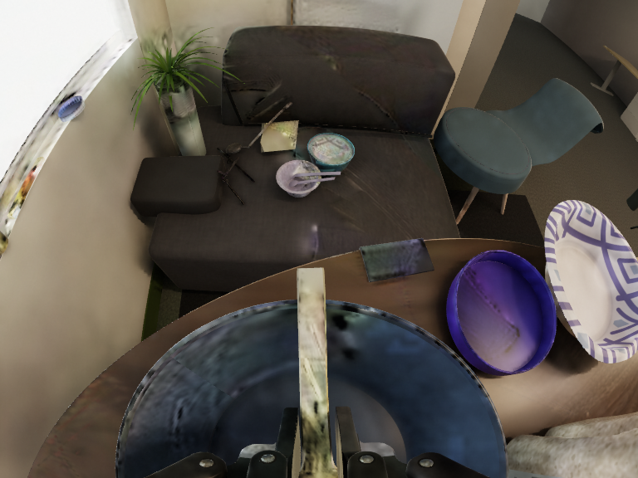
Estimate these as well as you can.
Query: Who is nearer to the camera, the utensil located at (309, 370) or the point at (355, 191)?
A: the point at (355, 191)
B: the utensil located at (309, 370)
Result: B
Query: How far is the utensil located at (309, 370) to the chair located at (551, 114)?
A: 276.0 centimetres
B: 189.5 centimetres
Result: B
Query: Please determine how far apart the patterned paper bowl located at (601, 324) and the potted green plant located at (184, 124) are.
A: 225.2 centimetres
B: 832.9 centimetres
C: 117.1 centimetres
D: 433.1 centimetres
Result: C
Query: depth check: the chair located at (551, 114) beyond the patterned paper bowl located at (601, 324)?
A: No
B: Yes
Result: B
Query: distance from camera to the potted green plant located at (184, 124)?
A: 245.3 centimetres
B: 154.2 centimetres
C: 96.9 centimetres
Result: C
